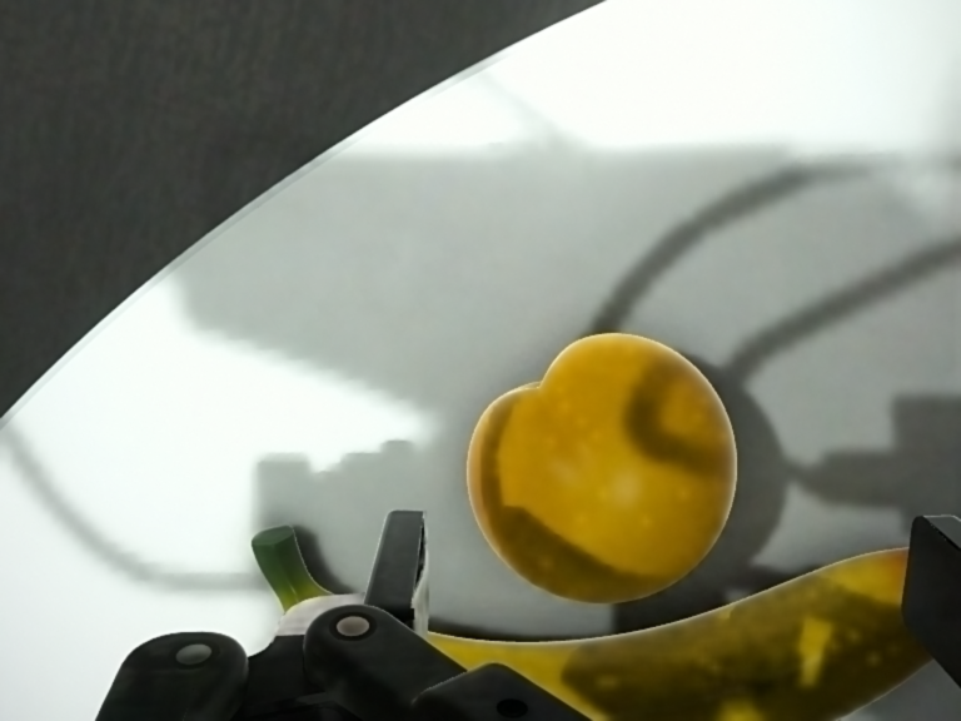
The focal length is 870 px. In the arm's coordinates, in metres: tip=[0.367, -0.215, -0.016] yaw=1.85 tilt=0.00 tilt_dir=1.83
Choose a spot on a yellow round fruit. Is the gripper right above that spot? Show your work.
Yellow round fruit: at (561, 485)
Where the gripper would land: (646, 513)
Error right in the picture ≈ -0.017 m
Error up in the picture ≈ 0.005 m
Picture right, in the arm's axes = (cos(yaw), sin(yaw)) = (cos(1.85), sin(1.85)) = (-0.276, 0.961)
Picture up, in the arm's axes = (-sin(yaw), cos(yaw)) = (-0.961, -0.276)
Move = error right × picture right + error up × picture up = -0.017 × (-0.276, 0.961) + 0.005 × (-0.961, -0.276) = (0.000, -0.018) m
Goal = tip + move = (0.367, -0.215) + (0.000, -0.018) = (0.367, -0.233) m
Length of the move = √(0.000² + (-0.018)²) = 0.018 m
Lined up (within 0.02 m)? 0.018 < 0.02, so yes
